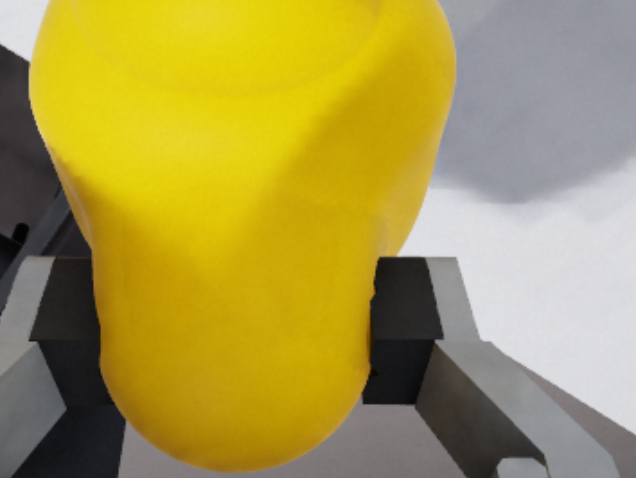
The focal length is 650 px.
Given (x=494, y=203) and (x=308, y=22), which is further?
(x=494, y=203)

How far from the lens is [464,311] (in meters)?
0.093

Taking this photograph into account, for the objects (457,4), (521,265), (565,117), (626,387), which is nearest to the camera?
(457,4)

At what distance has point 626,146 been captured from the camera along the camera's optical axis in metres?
0.338

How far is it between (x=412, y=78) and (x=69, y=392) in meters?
0.068

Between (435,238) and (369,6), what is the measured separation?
0.301 metres

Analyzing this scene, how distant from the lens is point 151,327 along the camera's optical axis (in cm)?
8.1

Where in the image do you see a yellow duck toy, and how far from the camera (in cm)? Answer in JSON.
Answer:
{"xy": [200, 182], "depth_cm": 8.4}

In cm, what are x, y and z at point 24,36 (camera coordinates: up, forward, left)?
(8.7, 26.6, 12.6)

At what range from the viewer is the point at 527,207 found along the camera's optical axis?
360 millimetres

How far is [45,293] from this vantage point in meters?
0.091

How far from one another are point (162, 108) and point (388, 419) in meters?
1.933

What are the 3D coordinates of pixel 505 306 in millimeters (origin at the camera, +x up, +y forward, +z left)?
(-42, 417, -117)

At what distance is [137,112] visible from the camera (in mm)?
81

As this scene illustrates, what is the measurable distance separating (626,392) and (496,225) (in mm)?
216

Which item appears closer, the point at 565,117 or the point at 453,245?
the point at 565,117

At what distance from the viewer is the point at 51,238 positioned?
2.025ft

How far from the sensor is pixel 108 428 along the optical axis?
2.621ft
